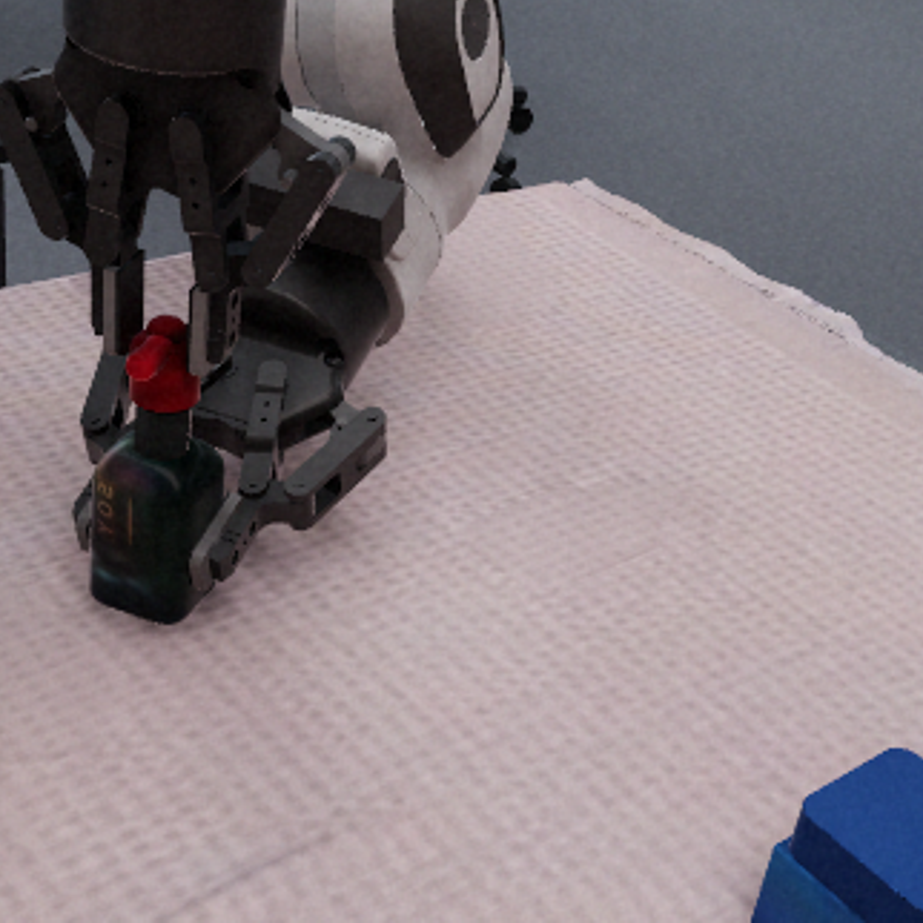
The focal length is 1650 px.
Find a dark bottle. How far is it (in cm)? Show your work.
Position in the image: (136, 577)
Opposite edges: (91, 511), (211, 517)
Span in pixels = sqrt((211 - 91)^2 + (517 - 511)^2) = 120 px
Actual span ≈ 4.7 cm
Depth = focal length * actual span / span in pixels = 1650 * 4.7 / 120 = 64.6 cm
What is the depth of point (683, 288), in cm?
101.9
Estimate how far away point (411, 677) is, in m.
0.673
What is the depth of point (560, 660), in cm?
69.6
